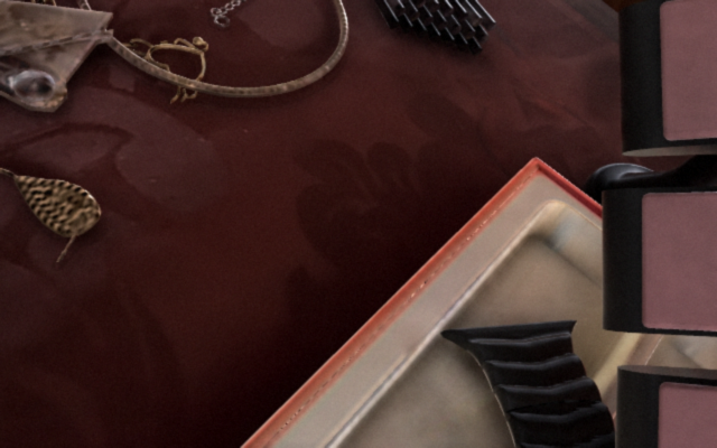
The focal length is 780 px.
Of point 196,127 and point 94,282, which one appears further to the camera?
point 196,127

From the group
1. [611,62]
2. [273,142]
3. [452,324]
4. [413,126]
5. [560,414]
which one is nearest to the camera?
[560,414]

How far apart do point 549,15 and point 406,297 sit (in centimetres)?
16.9

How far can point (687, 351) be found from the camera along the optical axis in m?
0.22

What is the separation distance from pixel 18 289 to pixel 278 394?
0.206 ft

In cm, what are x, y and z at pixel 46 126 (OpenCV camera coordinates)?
(-8.1, -2.5, 20.2)

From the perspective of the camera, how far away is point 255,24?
0.817 ft

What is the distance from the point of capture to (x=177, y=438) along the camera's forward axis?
6.50 inches

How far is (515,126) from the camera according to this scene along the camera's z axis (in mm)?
258

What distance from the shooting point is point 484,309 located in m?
0.21

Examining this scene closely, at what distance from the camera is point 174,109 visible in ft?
0.72

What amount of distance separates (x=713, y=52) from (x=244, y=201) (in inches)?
4.74

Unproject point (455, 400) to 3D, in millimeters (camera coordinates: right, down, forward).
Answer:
(23, 42, 187)

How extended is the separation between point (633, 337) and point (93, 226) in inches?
5.46

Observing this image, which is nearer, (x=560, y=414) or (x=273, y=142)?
(x=560, y=414)

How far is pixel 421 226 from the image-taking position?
0.22 meters

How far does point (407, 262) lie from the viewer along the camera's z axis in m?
0.21
